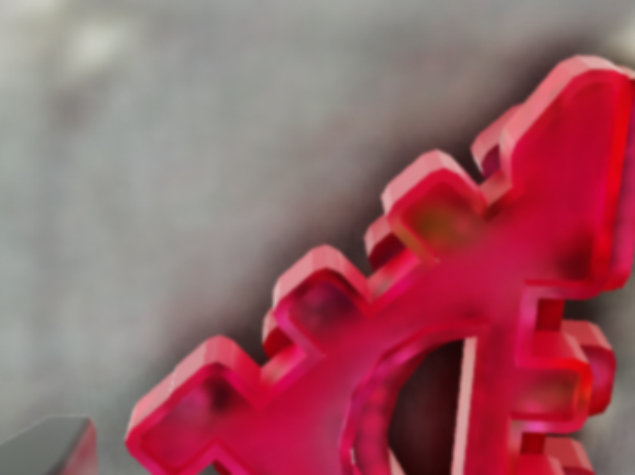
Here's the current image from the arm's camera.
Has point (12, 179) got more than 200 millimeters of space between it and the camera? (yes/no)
no
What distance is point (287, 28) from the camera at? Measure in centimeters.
11 centimeters
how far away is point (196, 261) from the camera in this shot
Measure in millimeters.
121 millimeters
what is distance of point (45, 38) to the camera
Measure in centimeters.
11 centimeters
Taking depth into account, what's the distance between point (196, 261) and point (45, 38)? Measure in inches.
1 inch
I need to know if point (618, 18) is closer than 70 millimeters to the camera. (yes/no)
no
